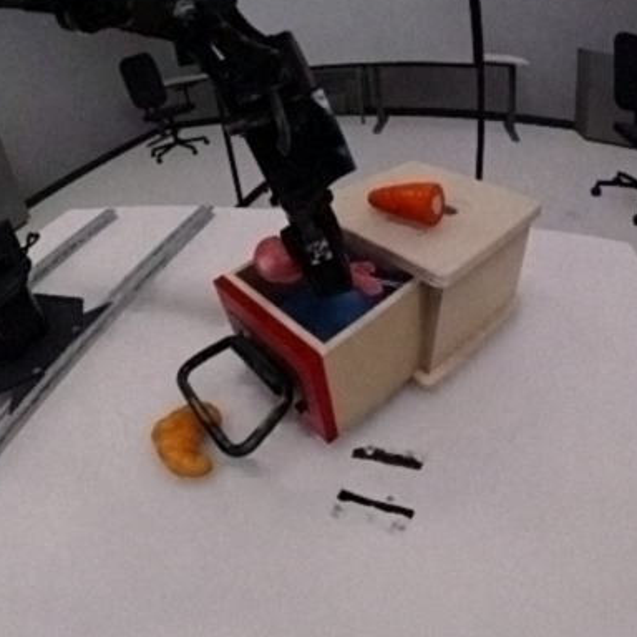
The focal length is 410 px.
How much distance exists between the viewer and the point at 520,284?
1.312 feet

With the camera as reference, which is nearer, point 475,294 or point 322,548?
point 322,548

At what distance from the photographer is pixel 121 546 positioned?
217 millimetres

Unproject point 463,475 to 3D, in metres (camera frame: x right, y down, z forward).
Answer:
(0.100, 0.105, 0.249)

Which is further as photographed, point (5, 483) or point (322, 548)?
point (5, 483)

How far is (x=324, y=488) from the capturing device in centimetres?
25.3

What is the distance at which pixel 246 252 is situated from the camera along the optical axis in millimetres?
498

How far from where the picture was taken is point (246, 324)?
0.27m

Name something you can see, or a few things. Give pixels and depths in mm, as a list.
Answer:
- orange brown toy croissant [176, 458]: 254 mm
- wooden drawer box [445, 272]: 236 mm

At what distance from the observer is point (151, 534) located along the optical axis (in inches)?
8.90

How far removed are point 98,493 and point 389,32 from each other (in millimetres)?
1830

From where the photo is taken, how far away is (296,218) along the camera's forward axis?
182mm

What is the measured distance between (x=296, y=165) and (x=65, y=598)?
0.30m

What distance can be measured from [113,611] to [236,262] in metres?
0.39

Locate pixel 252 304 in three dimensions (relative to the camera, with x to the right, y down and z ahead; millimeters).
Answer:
(-42, -9, 258)

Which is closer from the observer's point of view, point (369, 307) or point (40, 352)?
point (369, 307)

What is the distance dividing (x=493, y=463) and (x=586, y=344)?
164 millimetres

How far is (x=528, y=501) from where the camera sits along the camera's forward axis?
22.6cm
